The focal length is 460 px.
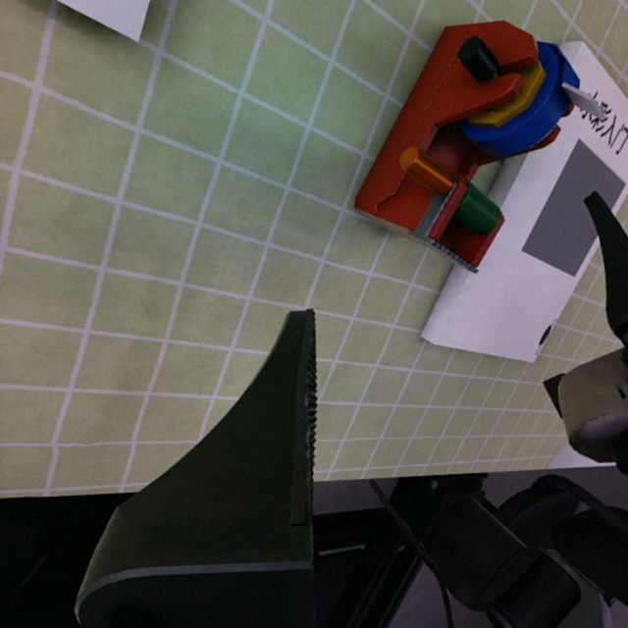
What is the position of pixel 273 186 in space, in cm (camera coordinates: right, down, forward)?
(-2.6, -8.1, 29.3)

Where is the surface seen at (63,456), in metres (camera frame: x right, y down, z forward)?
(-0.161, 0.092, 0.295)

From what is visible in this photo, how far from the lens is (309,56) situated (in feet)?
0.889

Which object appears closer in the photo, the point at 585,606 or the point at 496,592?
the point at 585,606

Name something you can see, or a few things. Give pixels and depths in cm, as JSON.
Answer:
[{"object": "green cylinder", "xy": [469, 209], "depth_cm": 27.2}, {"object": "roll", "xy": [547, 114], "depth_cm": 26.1}, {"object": "cutter", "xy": [426, 221], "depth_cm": 27.2}, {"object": "pin", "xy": [433, 181], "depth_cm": 25.5}]

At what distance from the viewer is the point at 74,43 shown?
8.42 inches

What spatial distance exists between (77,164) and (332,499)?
169.3cm

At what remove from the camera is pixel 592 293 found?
556 millimetres

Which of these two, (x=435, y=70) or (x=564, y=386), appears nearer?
(x=564, y=386)

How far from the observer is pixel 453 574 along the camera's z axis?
52.6 centimetres

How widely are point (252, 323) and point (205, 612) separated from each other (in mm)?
283

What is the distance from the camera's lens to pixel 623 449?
128mm

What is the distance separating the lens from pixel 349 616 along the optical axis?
610mm

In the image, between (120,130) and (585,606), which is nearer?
(120,130)

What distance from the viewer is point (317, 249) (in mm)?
329

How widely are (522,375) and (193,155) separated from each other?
0.460 m

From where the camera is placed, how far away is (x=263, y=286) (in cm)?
31.9

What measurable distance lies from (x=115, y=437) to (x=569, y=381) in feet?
0.904
